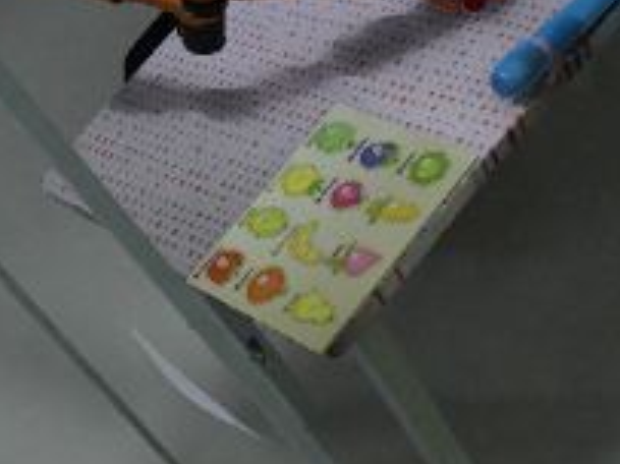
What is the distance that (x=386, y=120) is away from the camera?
149.4 cm

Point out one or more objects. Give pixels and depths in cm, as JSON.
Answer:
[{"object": "blue toy", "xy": [575, 16], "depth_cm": 143.4}, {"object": "puzzle board", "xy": [279, 319], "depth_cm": 137.3}]

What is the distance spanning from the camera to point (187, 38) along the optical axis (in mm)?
1526

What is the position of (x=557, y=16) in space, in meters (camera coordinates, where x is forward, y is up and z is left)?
(1.441, 0.253, -0.291)

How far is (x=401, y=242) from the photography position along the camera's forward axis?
4.498ft

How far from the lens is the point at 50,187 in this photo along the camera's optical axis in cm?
167.0

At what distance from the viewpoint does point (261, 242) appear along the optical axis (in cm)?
145.3

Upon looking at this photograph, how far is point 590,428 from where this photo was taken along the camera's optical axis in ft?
6.471

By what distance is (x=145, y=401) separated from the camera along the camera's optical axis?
7.769ft

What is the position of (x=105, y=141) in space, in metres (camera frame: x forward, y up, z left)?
(1.684, 0.122, 0.277)

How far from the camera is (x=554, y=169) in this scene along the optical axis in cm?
232.1
